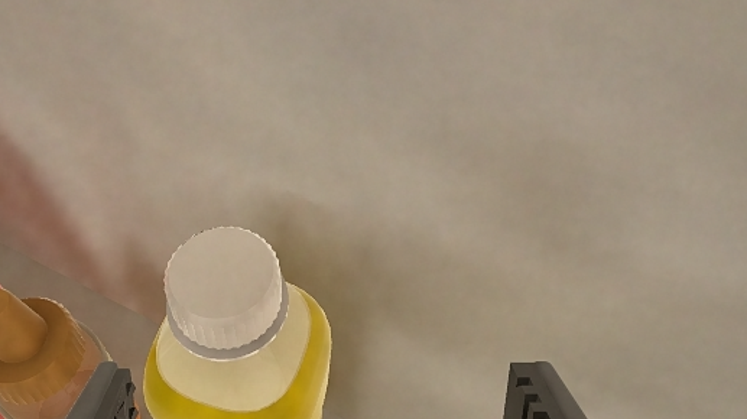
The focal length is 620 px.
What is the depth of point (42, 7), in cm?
19.7
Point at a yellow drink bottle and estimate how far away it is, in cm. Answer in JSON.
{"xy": [239, 400], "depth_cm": 17.4}
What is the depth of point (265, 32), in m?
0.16
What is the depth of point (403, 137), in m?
0.16
